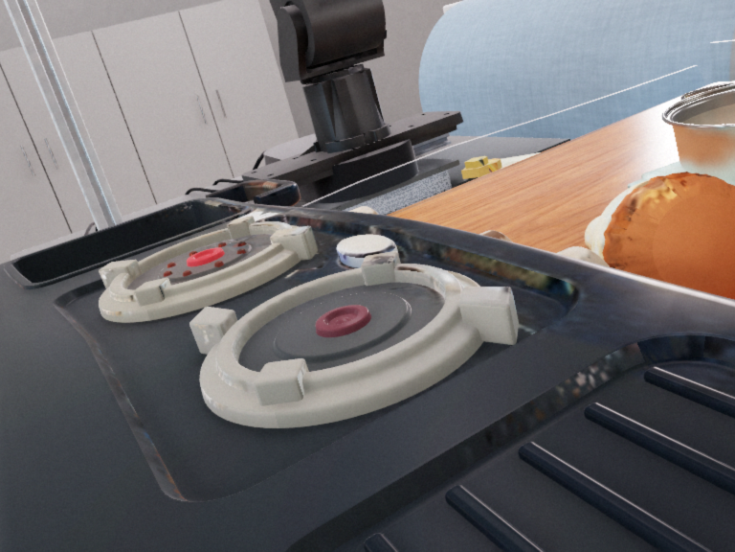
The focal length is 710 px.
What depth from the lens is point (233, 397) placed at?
0.541 ft

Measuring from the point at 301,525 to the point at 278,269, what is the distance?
0.480 feet

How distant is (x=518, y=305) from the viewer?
0.182 metres

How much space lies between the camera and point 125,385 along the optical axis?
0.654 feet

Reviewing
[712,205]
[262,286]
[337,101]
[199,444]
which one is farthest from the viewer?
[337,101]

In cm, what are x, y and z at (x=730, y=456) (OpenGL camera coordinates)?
(5.8, -2.9, -11.0)

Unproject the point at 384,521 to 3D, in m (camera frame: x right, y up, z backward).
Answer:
(0.003, -0.041, -0.117)

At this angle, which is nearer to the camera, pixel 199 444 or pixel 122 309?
pixel 199 444

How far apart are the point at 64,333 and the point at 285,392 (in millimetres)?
127

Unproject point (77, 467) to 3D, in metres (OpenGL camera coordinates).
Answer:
(-0.063, -0.041, -0.155)

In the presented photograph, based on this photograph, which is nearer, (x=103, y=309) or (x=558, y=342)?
(x=558, y=342)

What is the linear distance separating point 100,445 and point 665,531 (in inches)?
4.74

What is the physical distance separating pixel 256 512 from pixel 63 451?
0.064 metres

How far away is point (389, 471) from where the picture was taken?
0.124 metres

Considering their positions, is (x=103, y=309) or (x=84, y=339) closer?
(x=84, y=339)

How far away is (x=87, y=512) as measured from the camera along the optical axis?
0.450ft

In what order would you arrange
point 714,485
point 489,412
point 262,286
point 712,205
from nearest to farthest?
1. point 714,485
2. point 489,412
3. point 712,205
4. point 262,286

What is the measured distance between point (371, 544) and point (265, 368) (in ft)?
0.195

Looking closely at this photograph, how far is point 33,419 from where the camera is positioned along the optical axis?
185mm

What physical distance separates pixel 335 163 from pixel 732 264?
410mm

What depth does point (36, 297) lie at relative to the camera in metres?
0.310

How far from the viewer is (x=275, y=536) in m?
0.116

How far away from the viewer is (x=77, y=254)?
1.324ft
